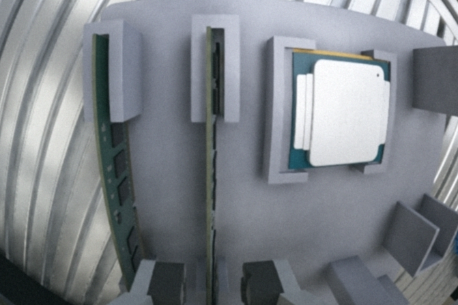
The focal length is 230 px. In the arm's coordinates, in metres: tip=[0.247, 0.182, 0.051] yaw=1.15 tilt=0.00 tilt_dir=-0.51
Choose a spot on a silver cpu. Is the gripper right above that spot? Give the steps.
Silver cpu: pixel (335, 114)
Going straight down, the gripper lands at: (213, 247)
Gap right in the picture ≈ 0.050 m
Gap up in the picture ≈ 0.053 m
Picture right, in the arm's axes = (cos(yaw), sin(yaw)) = (cos(1.15), sin(1.15)) = (0.408, 0.913)
Picture up, in the arm's axes = (-sin(yaw), cos(yaw)) = (-0.913, 0.408)
Move = gap right × picture right + gap up × picture up = 0.050 × (0.408, 0.913) + 0.053 × (-0.913, 0.408) = (-0.028, 0.067) m
Goal = tip + move = (0.247, 0.182) + (-0.028, 0.067) = (0.219, 0.249) m
Length of the move = √((-0.028)² + 0.067²) = 0.073 m
Lined up (within 0.02 m)? 0.073 ≥ 0.02, so no
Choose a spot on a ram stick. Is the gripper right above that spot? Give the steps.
Ram stick: pixel (213, 189)
Going straight down, the gripper lands at: (213, 247)
Gap right in the picture ≈ 0.000 m
Gap up in the picture ≈ 0.026 m
Picture right, in the arm's axes = (cos(yaw), sin(yaw)) = (cos(1.15), sin(1.15)) = (0.408, 0.913)
Picture up, in the arm's axes = (-sin(yaw), cos(yaw)) = (-0.913, 0.408)
Move = gap right × picture right + gap up × picture up = 0.000 × (0.408, 0.913) + 0.026 × (-0.913, 0.408) = (-0.024, 0.011) m
Goal = tip + move = (0.247, 0.182) + (-0.024, 0.011) = (0.223, 0.193) m
Length of the move = √((-0.024)² + 0.011²) = 0.026 m
Lined up (within 0.02 m)? 0.026 ≥ 0.02, so no
